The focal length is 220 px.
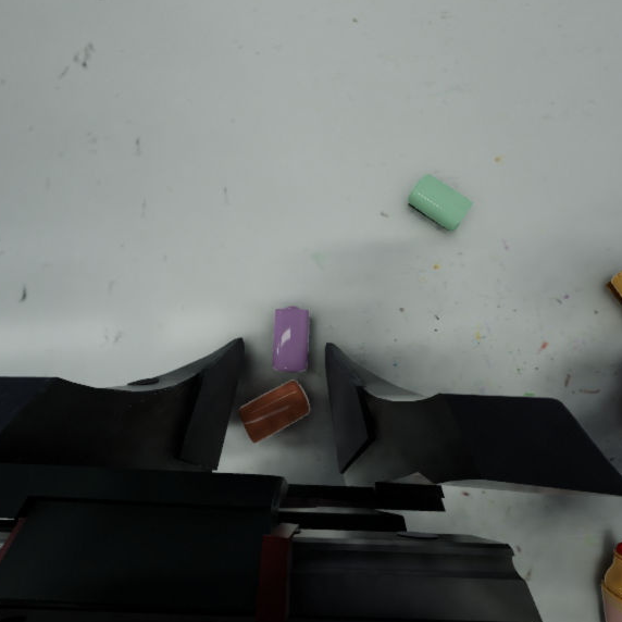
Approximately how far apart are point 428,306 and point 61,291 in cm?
27.4

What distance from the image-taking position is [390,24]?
21.3 cm

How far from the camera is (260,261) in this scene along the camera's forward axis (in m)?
0.16

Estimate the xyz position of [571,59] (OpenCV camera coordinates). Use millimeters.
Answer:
(232, -226, 220)

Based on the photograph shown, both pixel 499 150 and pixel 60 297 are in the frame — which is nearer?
pixel 60 297

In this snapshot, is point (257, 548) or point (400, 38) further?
point (400, 38)

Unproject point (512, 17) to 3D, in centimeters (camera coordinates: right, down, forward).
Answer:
(18.5, -27.3, 22.4)

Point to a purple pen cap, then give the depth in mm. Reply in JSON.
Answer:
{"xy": [287, 320], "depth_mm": 139}

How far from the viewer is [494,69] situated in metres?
0.21

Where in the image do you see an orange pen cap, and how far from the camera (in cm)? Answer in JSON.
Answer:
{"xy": [283, 406], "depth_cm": 12.8}

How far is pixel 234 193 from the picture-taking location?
17.2 cm

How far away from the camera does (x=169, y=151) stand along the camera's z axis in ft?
0.57

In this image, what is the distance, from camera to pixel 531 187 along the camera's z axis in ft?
0.63

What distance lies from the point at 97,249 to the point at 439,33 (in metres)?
0.35

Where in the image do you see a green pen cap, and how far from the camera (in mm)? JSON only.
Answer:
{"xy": [444, 208], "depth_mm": 163}

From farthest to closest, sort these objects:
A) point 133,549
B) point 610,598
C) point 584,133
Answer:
point 584,133 > point 610,598 > point 133,549

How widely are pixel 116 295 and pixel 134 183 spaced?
3.67 inches

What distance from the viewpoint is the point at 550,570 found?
14.3 cm

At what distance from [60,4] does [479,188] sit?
41.5cm

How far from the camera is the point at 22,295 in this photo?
144 mm
